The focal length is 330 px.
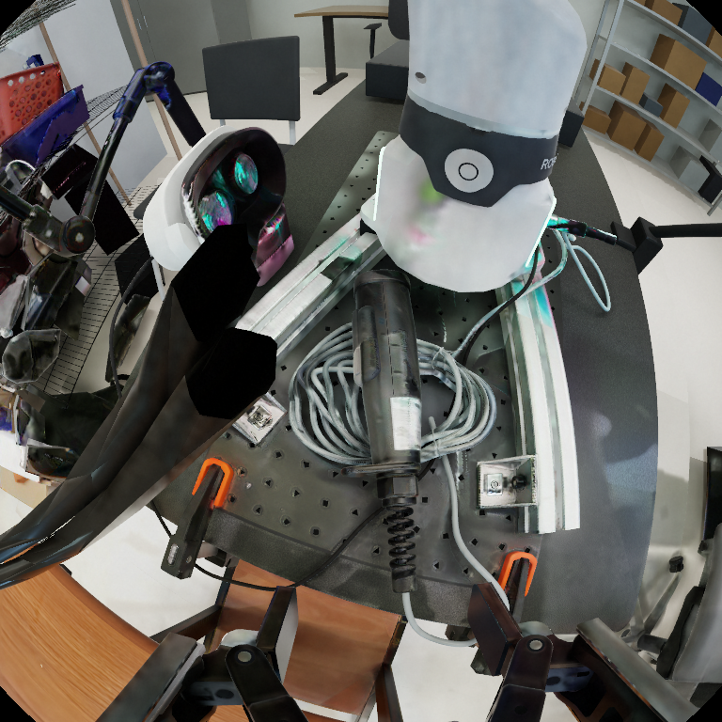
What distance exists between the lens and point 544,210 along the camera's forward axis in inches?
8.37

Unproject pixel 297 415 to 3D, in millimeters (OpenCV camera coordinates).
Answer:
(-51, 44, 264)

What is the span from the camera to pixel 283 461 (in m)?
0.265

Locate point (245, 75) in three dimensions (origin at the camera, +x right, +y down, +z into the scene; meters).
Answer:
(-0.374, -0.927, 0.763)

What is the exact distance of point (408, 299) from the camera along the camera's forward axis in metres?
0.280

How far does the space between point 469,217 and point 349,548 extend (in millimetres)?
262

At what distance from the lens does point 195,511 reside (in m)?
0.219

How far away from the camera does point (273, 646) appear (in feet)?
0.242

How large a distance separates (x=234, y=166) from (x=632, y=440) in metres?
0.503

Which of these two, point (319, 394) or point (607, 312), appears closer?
point (319, 394)

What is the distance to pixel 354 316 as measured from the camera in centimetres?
27.0

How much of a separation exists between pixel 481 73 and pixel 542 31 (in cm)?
4.3

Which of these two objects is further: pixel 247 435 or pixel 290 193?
pixel 290 193

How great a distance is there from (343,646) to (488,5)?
111.2cm

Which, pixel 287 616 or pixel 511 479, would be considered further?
pixel 511 479

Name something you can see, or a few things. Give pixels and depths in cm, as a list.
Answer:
- grey cable (457, 374): 26.0 cm
- handheld controller (388, 422): 22.8 cm
- side chair (247, 94): 82.1 cm

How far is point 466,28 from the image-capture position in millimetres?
102

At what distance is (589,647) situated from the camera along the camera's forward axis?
0.056 meters
